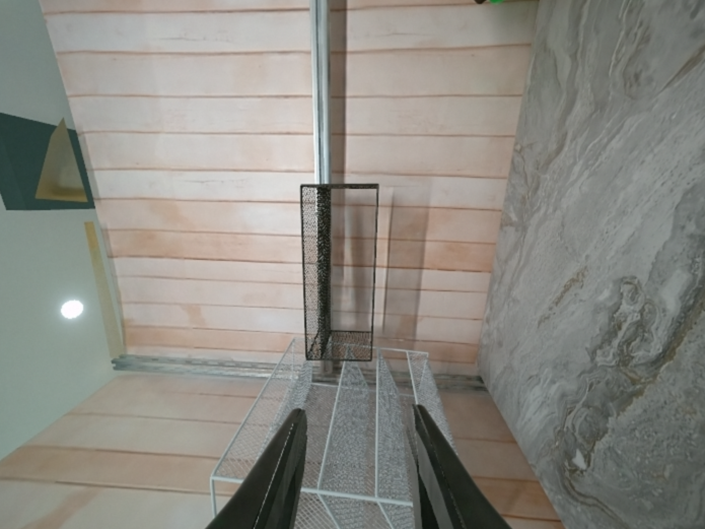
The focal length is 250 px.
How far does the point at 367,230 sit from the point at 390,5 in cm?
41.1

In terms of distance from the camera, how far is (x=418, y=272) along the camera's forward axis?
0.576 m

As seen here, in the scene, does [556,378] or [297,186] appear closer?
[556,378]

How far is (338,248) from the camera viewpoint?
58.7 cm

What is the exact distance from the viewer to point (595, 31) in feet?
0.946

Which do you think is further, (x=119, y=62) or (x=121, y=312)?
(x=121, y=312)

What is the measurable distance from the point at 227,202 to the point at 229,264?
148 mm

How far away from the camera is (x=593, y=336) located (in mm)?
264

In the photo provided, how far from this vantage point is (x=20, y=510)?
402 millimetres

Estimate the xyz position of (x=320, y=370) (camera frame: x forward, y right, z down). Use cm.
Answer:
(64.9, -7.9, 28.0)

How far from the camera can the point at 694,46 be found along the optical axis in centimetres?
19.1

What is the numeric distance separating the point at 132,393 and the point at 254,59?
2.614 ft

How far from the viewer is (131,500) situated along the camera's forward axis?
1.333 feet

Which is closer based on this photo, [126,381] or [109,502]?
[109,502]

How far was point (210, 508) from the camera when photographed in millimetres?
389

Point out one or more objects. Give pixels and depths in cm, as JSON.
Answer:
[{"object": "white wire rack", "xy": [351, 497], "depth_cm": 26.4}, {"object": "black wire basket", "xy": [326, 321], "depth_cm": 52.4}]

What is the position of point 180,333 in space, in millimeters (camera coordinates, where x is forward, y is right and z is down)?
(689, -453, 188)

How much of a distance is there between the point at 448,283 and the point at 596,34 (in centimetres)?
43.0
